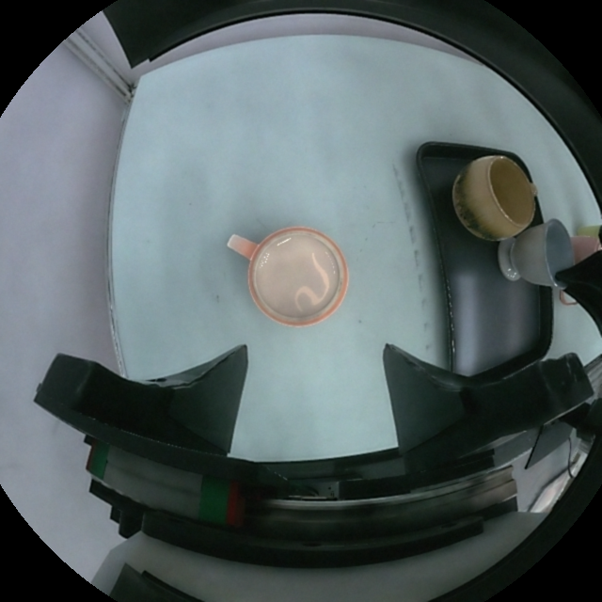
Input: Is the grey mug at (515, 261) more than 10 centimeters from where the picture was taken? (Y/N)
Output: Y
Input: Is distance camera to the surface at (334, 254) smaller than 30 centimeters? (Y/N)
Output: Y
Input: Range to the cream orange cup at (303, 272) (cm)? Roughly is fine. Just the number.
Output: 19
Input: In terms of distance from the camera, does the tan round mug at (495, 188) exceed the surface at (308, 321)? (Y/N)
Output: Y
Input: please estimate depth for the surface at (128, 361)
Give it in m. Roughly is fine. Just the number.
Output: 0.29
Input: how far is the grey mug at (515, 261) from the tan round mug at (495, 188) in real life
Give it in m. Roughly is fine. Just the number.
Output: 0.11
